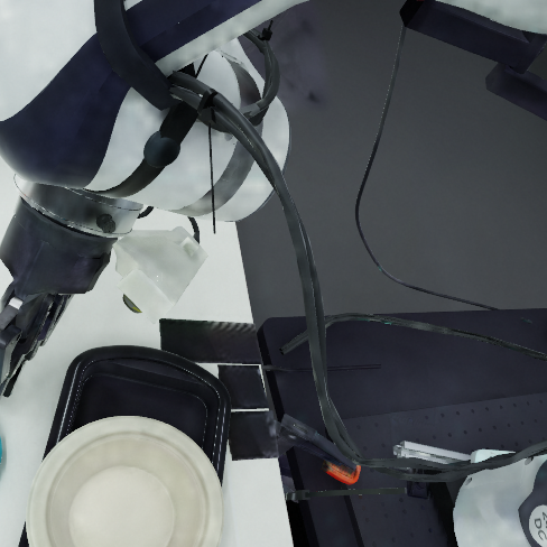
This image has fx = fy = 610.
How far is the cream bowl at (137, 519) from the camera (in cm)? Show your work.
Real span ~ 15.7 cm
Edges: (25, 516), (224, 516)
Span in the image = 224 - 25 = 199 px
Distance = focal length * real span / span in the image = 610 * 15.7 / 199 = 48.1 cm
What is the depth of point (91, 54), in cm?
24.8
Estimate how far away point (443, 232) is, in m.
2.135
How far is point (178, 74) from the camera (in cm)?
25.2
